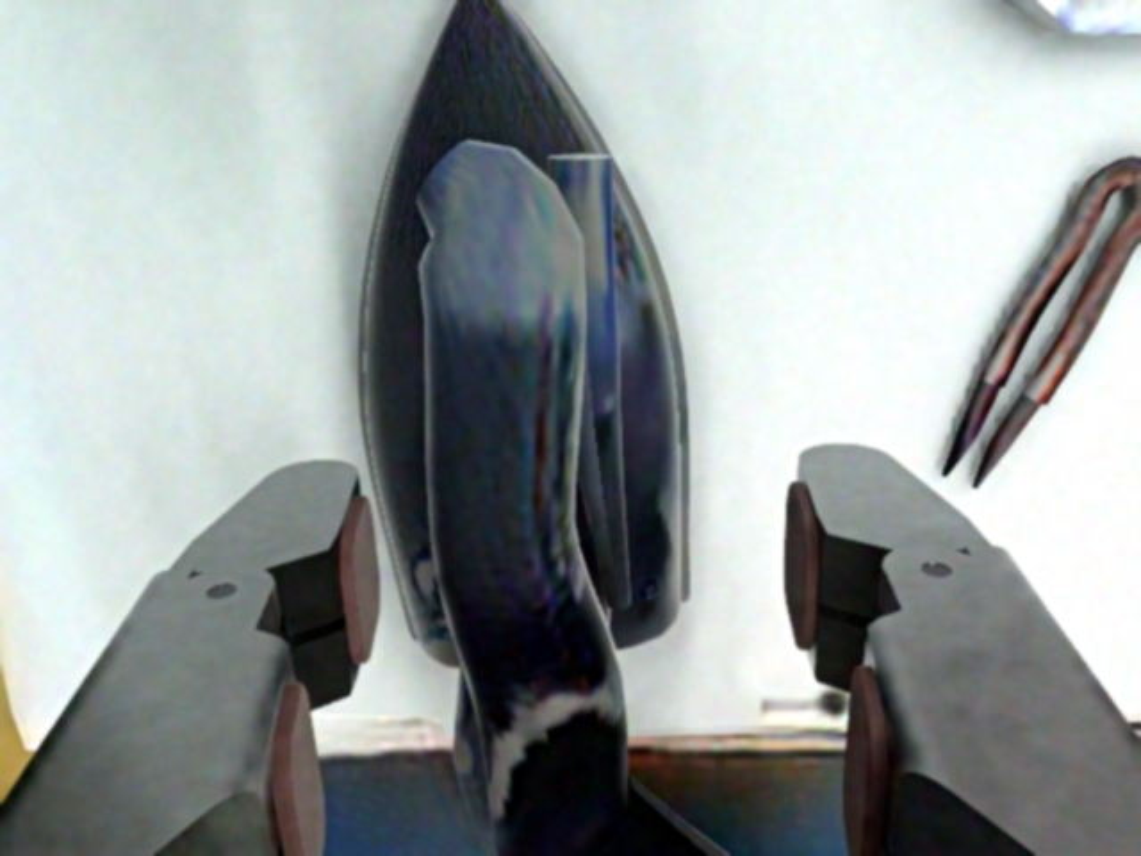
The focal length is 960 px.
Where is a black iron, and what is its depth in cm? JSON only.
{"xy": [532, 250], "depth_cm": 17.2}
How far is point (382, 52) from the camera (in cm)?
27.1
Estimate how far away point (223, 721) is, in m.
0.130
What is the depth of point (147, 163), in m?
0.280
